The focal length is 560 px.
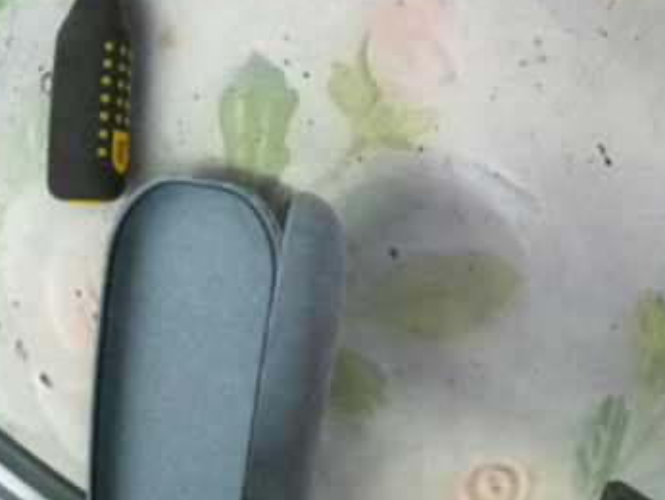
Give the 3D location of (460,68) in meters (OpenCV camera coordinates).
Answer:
(0.044, -0.062, 0.182)

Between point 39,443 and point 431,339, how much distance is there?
0.524 feet

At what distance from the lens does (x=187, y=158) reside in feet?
0.61

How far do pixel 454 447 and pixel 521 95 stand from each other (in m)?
0.13

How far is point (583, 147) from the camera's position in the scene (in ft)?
0.60

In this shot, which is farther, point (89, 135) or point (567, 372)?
point (567, 372)

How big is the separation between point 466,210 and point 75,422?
0.17 m

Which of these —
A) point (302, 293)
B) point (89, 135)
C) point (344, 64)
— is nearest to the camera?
point (302, 293)

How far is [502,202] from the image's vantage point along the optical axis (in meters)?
0.18

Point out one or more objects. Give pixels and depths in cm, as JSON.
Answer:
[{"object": "black screwdriver", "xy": [89, 50], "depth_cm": 16.0}, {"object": "blue glasses case", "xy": [229, 343], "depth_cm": 18.9}]

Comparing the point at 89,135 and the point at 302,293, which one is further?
the point at 89,135

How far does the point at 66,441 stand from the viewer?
0.20 m

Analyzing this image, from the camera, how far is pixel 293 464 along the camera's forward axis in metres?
0.12

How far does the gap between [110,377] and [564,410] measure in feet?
0.54

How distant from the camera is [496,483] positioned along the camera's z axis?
7.53 inches

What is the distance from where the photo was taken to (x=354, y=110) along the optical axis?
0.18 metres

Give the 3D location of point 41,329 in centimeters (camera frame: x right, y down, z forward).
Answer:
(-11.1, 3.3, 19.4)

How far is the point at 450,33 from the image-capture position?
0.594 feet
